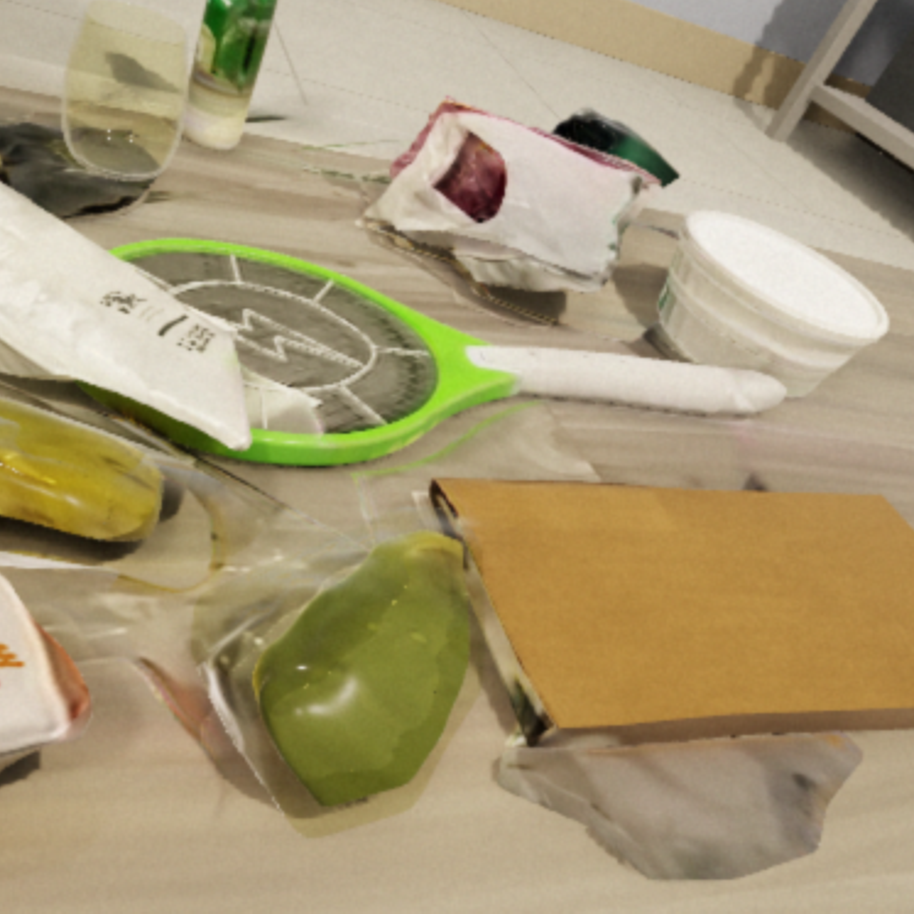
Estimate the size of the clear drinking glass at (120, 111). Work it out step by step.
Physical size ≈ 12.3 cm
Edge pixels: (108, 175), (142, 7)
Size in pixels = √((142 - 108)² + (175 - 7)²) = 171 px
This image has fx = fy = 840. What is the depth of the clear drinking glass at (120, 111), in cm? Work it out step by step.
Depth = focal length × physical size / size in pixels = 840 × 12.3 / 171 = 60.4 cm
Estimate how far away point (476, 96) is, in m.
1.116
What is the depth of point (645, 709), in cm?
36.9
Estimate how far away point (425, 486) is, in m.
0.477
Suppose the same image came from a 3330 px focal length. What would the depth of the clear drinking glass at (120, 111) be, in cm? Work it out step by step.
Depth = focal length × physical size / size in pixels = 3330 × 12.3 / 171 = 239.5 cm
